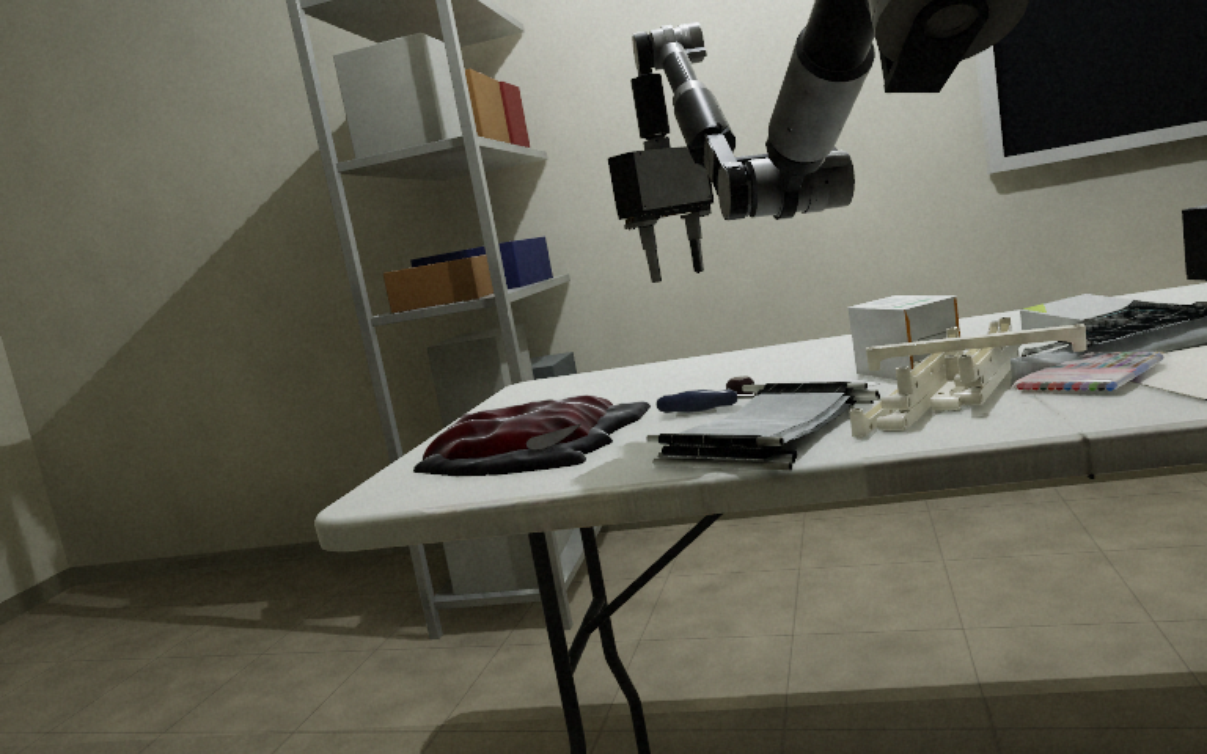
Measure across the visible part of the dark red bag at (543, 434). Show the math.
Physical span ≈ 30.7 cm
Edge pixels: (425, 449), (631, 424)
Span in pixels = √((631 − 425)² + (449 − 424)²) = 208 px
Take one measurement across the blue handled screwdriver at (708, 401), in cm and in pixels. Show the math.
Physical span ≈ 11.8 cm
Edge pixels: (656, 401), (737, 401)
Span in pixels = 737 − 656 = 81 px
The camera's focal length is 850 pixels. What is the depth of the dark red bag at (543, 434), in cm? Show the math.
Distance from the camera = focal length × physical span / span in pixels = 850 × 30.7 / 208 = 125.5 cm
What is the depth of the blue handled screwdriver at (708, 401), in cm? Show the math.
Distance from the camera = focal length × physical span / span in pixels = 850 × 11.8 / 81 = 123.8 cm
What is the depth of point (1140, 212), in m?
2.593
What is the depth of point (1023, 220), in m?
2.660
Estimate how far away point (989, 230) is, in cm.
268.4
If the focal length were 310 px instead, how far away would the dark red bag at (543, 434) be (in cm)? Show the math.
Distance from the camera = focal length × physical span / span in pixels = 310 × 30.7 / 208 = 45.8 cm
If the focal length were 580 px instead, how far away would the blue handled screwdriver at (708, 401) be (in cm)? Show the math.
Distance from the camera = focal length × physical span / span in pixels = 580 × 11.8 / 81 = 84.5 cm
